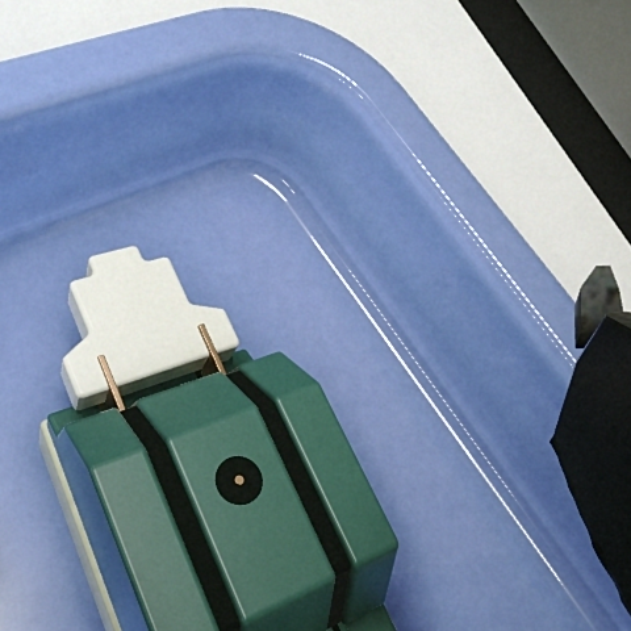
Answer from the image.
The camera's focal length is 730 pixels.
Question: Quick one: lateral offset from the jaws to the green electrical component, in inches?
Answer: left by 0.3

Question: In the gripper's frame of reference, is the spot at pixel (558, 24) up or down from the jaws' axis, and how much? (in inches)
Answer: up by 0.8

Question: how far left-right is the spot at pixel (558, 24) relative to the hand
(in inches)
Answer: right by 3.9

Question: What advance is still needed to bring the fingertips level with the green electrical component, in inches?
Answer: 0.3

